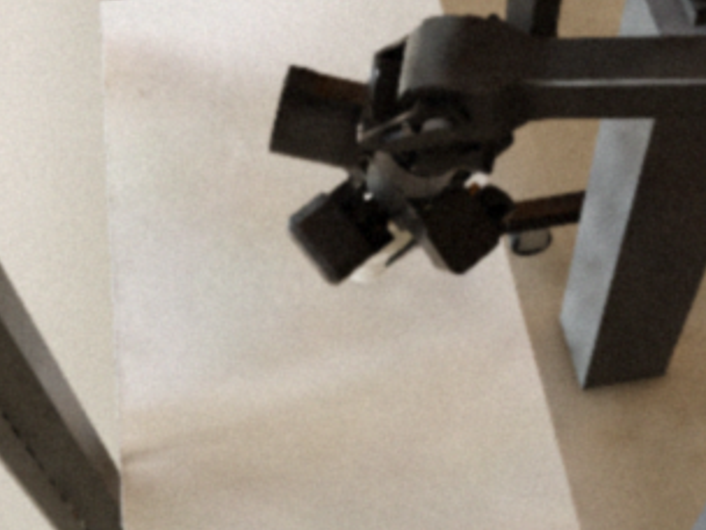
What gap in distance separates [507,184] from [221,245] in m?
1.030

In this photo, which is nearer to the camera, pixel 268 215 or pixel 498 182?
pixel 268 215

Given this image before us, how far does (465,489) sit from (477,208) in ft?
1.015

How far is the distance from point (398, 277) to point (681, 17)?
43.4cm

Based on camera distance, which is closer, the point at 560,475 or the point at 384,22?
the point at 560,475

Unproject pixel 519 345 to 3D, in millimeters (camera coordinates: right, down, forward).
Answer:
(161, 77, 1111)

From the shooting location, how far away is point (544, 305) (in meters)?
1.981

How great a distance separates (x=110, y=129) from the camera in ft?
4.203

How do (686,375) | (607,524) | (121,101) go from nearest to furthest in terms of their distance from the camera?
(121,101)
(607,524)
(686,375)

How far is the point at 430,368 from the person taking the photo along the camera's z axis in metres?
1.102

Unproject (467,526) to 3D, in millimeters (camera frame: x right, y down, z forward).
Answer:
(102, 231, 1016)

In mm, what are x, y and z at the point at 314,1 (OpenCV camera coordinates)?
(-45, -313, 1372)

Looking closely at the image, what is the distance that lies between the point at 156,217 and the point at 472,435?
407mm

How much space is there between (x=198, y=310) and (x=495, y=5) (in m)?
1.419

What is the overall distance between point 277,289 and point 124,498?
25.4cm

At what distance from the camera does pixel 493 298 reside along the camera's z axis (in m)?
1.140

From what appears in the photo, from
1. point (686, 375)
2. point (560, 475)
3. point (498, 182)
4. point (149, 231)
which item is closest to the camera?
point (560, 475)

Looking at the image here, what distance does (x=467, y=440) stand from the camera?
1.060 meters

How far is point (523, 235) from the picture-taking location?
1.966 meters

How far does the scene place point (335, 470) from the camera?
3.448 feet

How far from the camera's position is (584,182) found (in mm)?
2117

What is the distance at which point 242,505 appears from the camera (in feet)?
3.404

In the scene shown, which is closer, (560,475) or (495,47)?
(495,47)
